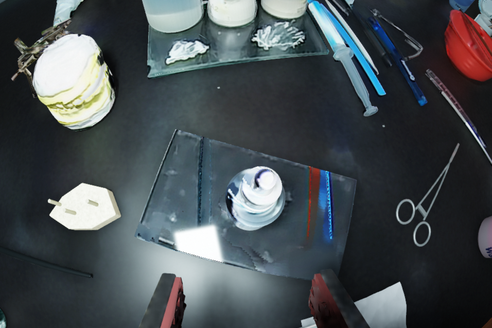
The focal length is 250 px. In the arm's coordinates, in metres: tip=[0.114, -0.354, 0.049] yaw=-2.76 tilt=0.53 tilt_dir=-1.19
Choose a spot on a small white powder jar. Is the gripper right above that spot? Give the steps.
Small white powder jar: at (274, 4)
Where the gripper would land: (239, 271)
Error right in the picture ≈ 0.039 m
Error up in the picture ≈ 0.241 m
Picture right, in the arm's axes = (cos(yaw), sin(yaw)) = (cos(-2.76), sin(-2.76)) = (-0.928, -0.372)
Picture up, in the arm's axes = (-sin(yaw), cos(yaw)) = (0.372, -0.928)
Move = error right × picture right + error up × picture up = 0.039 × (-0.928, -0.372) + 0.241 × (0.372, -0.928) = (0.053, -0.238) m
Target = tip + move = (0.114, -0.354) + (0.053, -0.238) = (0.167, -0.592) m
Distance to move = √(0.053² + (-0.238)²) = 0.244 m
Lined up (within 0.02 m)? 0.244 ≥ 0.02, so no
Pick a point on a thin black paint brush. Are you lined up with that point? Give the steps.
Thin black paint brush: at (31, 260)
Where the gripper would land: (239, 271)
Error right in the picture ≈ -0.172 m
Error up in the picture ≈ -0.013 m, after correcting for the viewing angle (in raw pixels, the point is above the landing spot)
Picture right, in the arm's axes = (cos(yaw), sin(yaw)) = (cos(-2.76), sin(-2.76)) = (-0.928, -0.372)
Picture up, in the arm's axes = (-sin(yaw), cos(yaw)) = (0.372, -0.928)
Move = error right × picture right + error up × picture up = -0.172 × (-0.928, -0.372) + (-0.013) × (0.372, -0.928) = (0.155, 0.076) m
Target = tip + move = (0.114, -0.354) + (0.155, 0.076) = (0.269, -0.278) m
Distance to move = √(0.155² + 0.076²) = 0.173 m
Lined up (within 0.02 m)? 0.173 ≥ 0.02, so no
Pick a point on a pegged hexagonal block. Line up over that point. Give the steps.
Pegged hexagonal block: at (85, 206)
Where the gripper would land: (239, 271)
Error right in the picture ≈ -0.115 m
Error up in the picture ≈ 0.040 m
Picture right, in the arm's axes = (cos(yaw), sin(yaw)) = (cos(-2.76), sin(-2.76)) = (-0.928, -0.372)
Picture up, in the arm's axes = (-sin(yaw), cos(yaw)) = (0.372, -0.928)
Move = error right × picture right + error up × picture up = -0.115 × (-0.928, -0.372) + 0.040 × (0.372, -0.928) = (0.122, 0.006) m
Target = tip + move = (0.114, -0.354) + (0.122, 0.006) = (0.236, -0.348) m
Distance to move = √(0.122² + 0.006²) = 0.122 m
Lined up to begin with (within 0.02 m)? 0.122 ≥ 0.02, so no
